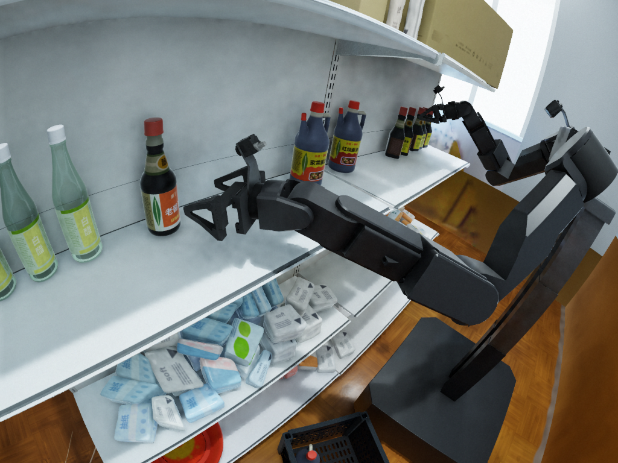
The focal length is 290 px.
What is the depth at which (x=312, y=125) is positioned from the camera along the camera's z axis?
26.07 inches

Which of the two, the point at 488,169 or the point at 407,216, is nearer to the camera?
the point at 488,169

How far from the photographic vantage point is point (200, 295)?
422 millimetres

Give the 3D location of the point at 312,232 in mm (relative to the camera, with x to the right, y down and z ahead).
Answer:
(5, 1, 427)

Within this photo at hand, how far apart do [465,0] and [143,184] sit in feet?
3.276

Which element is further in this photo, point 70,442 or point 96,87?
point 70,442

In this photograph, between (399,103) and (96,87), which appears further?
(399,103)

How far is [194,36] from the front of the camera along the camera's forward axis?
0.421 meters

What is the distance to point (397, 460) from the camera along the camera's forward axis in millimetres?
938

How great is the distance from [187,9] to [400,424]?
1258mm

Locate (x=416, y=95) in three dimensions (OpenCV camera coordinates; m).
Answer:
(0.488, -0.616, 1.174)

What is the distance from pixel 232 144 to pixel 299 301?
1.568ft

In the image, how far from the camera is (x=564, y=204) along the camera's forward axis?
37.4 centimetres

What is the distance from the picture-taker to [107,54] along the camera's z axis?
330 millimetres

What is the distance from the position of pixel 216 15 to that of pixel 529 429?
2.054m

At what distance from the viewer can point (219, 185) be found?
513 mm

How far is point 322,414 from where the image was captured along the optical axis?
1100 millimetres

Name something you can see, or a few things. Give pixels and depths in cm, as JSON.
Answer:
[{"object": "tissue pack", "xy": [283, 330], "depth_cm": 76.1}, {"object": "black crate", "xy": [372, 448], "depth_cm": 81.5}, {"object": "dark soy bottle", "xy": [164, 212], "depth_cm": 48.6}]
